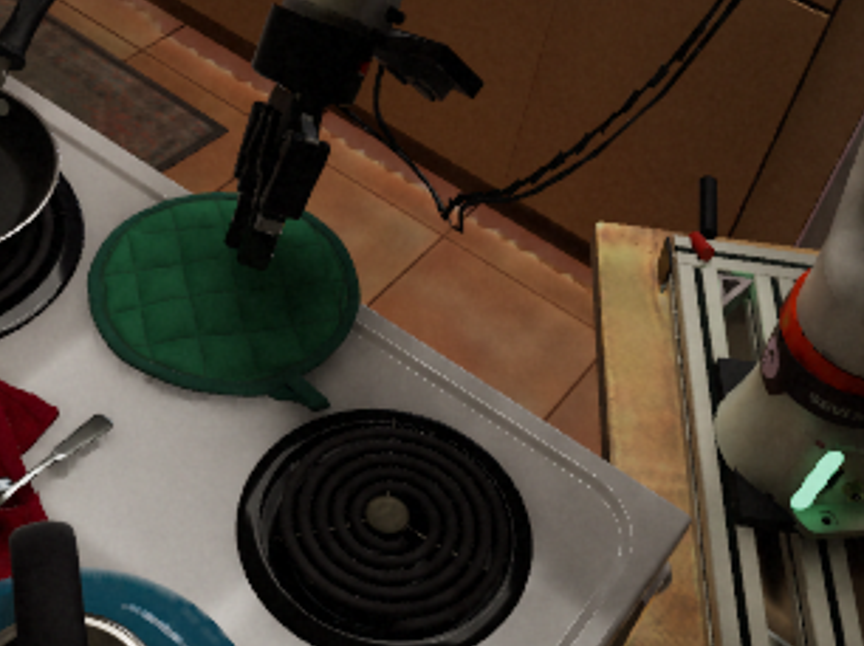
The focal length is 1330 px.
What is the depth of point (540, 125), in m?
2.19
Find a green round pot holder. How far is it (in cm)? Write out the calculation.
Pixel: (139, 291)
Edge pixels: (93, 257), (349, 329)
Apparent size = √((349 - 93)² + (329 - 257)²) = 266 px
Real size ≈ 19.3 cm
Distance from the camera = focal length · real size / apparent size = 1330 · 19.3 / 266 = 96.5 cm
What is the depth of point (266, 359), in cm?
93.8
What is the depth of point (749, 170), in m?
2.00
